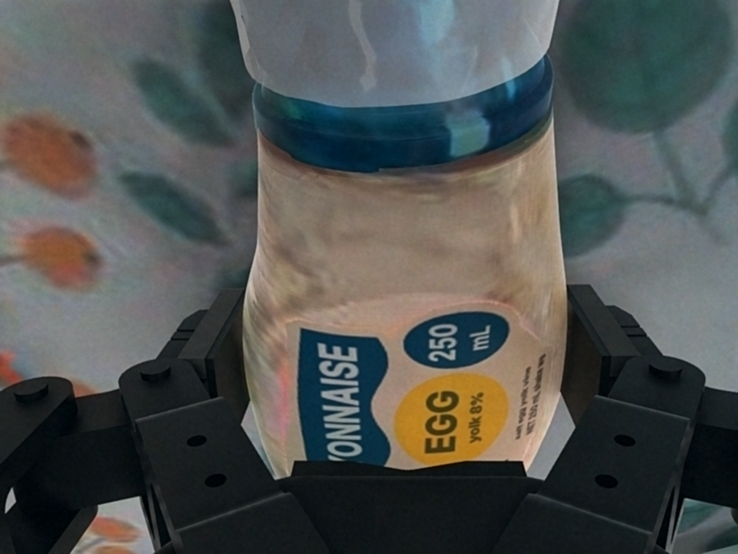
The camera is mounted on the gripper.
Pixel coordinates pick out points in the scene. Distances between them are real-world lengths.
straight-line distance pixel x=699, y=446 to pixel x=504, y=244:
43 millimetres.
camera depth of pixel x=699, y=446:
104 millimetres.
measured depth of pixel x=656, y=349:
126 millimetres.
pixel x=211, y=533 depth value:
66 millimetres.
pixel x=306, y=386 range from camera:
130 millimetres.
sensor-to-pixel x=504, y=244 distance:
107 millimetres.
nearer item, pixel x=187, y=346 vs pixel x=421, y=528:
Pixel x=421, y=528.
